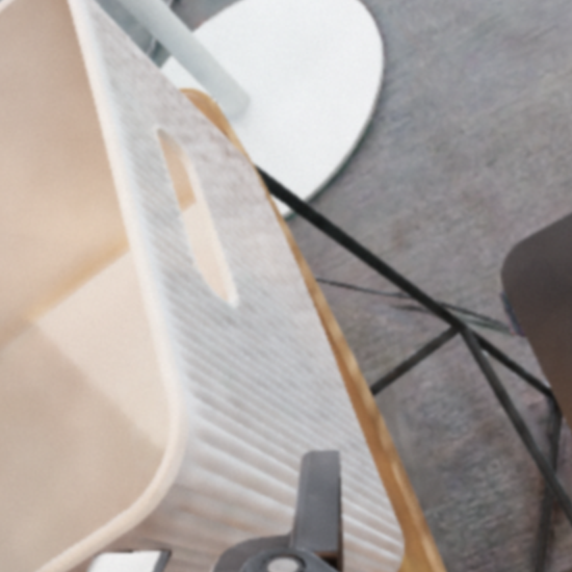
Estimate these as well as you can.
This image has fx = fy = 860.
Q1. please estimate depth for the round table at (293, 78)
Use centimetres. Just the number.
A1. 166

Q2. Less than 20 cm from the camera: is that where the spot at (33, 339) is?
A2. nope

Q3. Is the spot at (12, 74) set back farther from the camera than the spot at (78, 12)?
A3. yep

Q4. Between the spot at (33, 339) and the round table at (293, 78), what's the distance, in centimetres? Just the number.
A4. 121

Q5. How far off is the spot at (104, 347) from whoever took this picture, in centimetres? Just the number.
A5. 51

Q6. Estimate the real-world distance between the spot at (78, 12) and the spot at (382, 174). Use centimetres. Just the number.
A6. 111

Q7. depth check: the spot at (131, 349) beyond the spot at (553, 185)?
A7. nope

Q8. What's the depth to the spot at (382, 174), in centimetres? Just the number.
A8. 145

